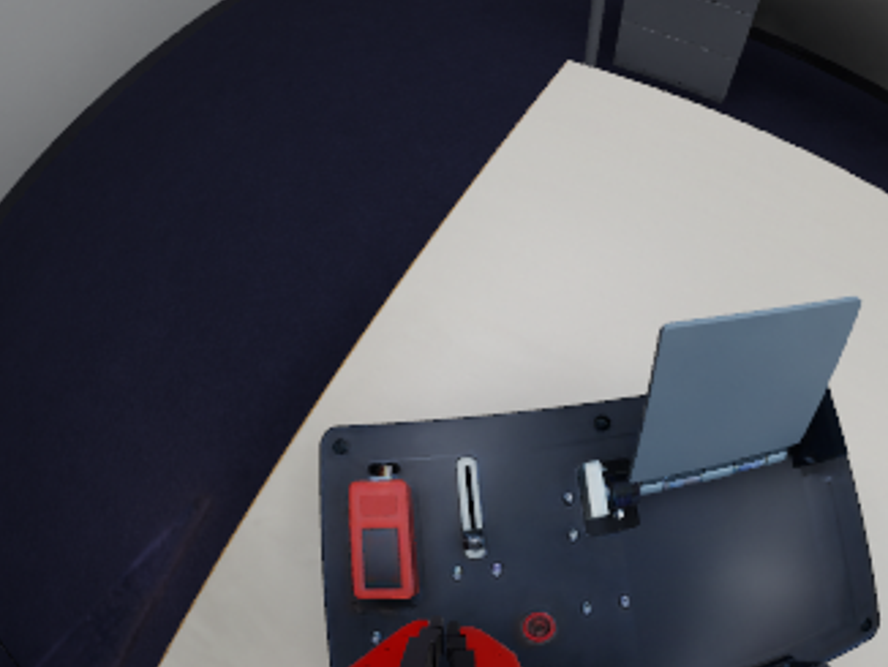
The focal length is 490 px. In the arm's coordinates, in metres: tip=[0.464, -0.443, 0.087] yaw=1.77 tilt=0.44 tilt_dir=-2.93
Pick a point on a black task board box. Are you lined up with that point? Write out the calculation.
Black task board box: at (630, 575)
Going straight down, the gripper lands at: (497, 612)
Offset right in the picture ≈ 0.055 m
Offset up in the picture ≈ 0.012 m
Picture right, in the arm's axes = (cos(yaw), sin(yaw)) = (cos(1.77), sin(1.77)) = (-0.198, 0.980)
Picture up, in the arm's axes = (-sin(yaw), cos(yaw)) = (-0.980, -0.198)
Move = offset right × picture right + offset up × picture up = 0.055 × (-0.198, 0.980) + 0.012 × (-0.980, -0.198) = (-0.023, 0.052) m
Goal = tip + move = (0.464, -0.443) + (-0.023, 0.052) = (0.441, -0.391) m
Distance to move = √((-0.023)² + 0.052²) = 0.057 m
Lined up (within 0.02 m)? 0.057 ≥ 0.02, so no
